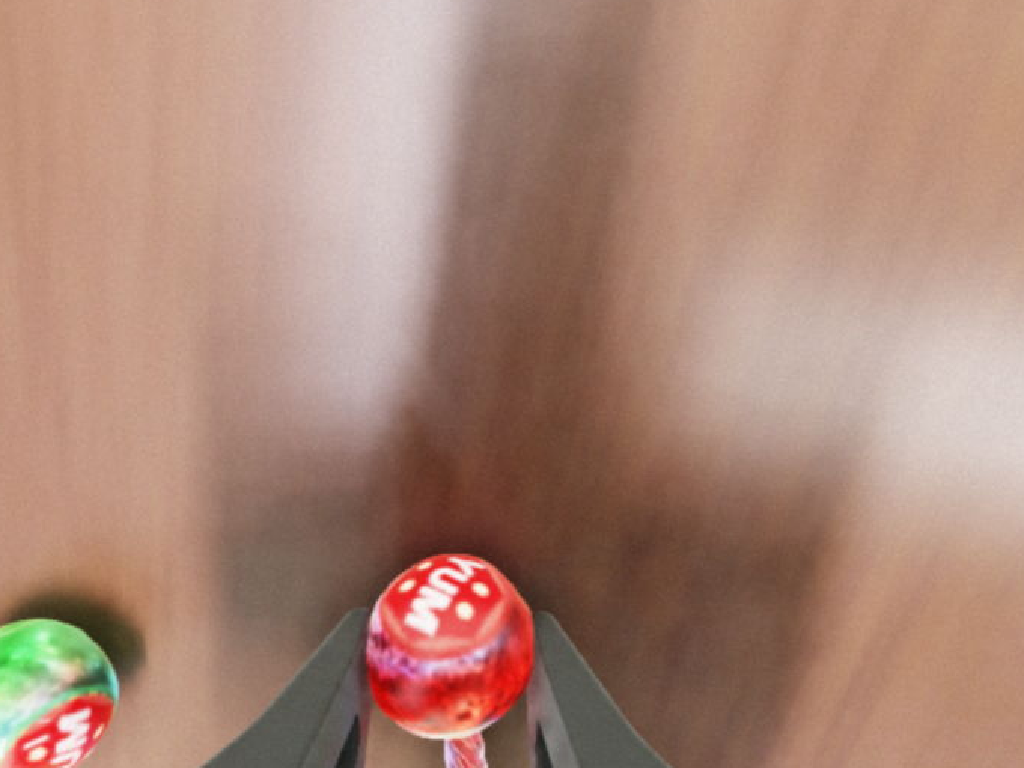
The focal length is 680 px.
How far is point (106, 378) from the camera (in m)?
0.106
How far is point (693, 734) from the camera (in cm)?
12.9
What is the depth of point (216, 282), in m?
0.101
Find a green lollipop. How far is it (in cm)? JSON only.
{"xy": [3, 741], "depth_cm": 10.0}
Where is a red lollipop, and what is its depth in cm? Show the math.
Position in the image: (467, 637)
Opposite edges: (367, 644), (517, 699)
Size in pixels = √((517 − 367)² + (699 − 644)²) = 160 px
Physical size ≈ 2.3 cm
Depth = focal length × physical size / size in pixels = 680 × 2.3 / 160 = 9.8 cm
